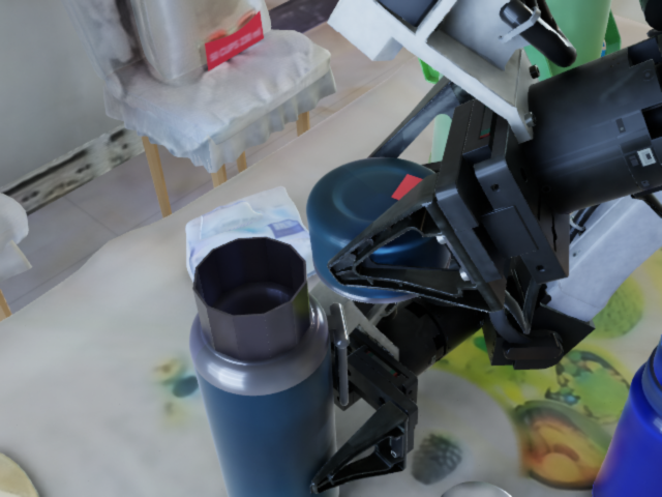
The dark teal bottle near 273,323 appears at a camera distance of 15.5 inches.
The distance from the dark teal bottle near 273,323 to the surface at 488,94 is 7.0 inches.
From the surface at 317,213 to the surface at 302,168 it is 21.8 inches.
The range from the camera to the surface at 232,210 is 27.7 inches.
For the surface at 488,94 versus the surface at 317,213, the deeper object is the surface at 317,213.
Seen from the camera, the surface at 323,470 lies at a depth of 19.4 inches.
